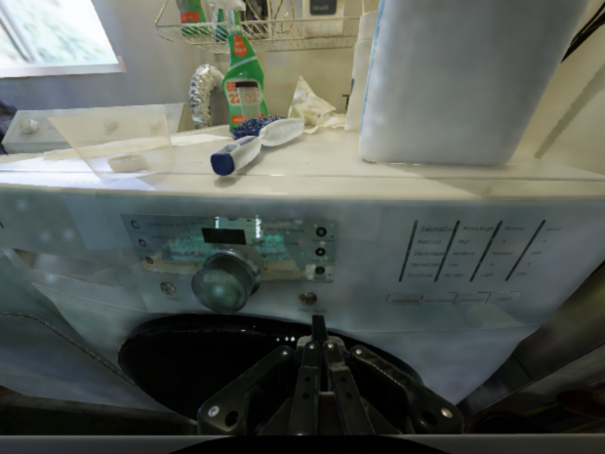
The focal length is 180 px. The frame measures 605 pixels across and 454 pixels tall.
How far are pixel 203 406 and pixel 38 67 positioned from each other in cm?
186.3

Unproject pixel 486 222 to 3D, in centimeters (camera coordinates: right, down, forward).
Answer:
(14.6, -0.4, 14.0)

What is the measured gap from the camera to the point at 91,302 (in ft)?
0.820

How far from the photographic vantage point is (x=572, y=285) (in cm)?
16.9

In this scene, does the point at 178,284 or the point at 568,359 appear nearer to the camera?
the point at 178,284

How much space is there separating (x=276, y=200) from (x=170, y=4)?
126.1cm

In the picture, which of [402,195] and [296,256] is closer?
[402,195]

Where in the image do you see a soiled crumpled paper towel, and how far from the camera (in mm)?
[312, 111], 528 mm

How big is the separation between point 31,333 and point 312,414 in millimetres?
717

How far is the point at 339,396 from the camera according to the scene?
89 millimetres

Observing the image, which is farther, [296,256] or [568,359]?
[568,359]

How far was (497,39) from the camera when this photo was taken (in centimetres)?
14.2

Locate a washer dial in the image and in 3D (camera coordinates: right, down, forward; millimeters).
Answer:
(228, 276), at (-59, 41, 152)

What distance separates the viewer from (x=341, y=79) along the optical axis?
0.859m

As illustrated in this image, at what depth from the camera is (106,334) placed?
0.296 m

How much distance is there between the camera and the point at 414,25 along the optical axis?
15.1cm

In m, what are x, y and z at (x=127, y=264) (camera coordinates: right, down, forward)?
(-0.186, 0.040, 0.201)

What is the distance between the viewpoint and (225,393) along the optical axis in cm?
9.6

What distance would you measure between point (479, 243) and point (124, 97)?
1.590m
